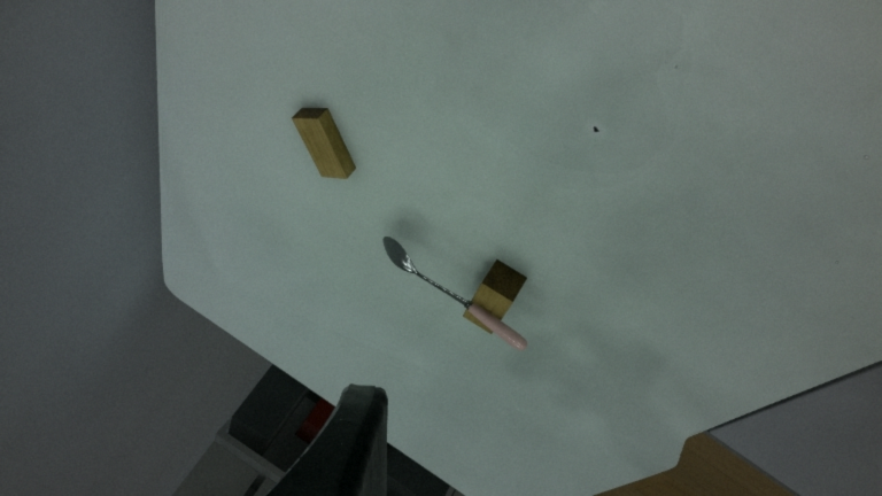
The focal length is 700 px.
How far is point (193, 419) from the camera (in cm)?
185.5
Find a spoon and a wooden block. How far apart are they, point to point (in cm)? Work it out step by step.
Spoon: at (405, 262), depth ≈ 56.5 cm
Wooden block: at (322, 147), depth ≈ 54.3 cm
Gap across the image ≈ 11.0 cm
Depth gap = 56.5 − 54.3 = 2.2 cm
Straight-line distance = √(gap across the image² + depth gap²) = √(11.0² + 2.2²) = 11.2 cm
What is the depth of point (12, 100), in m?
0.48
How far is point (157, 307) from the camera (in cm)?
103.1
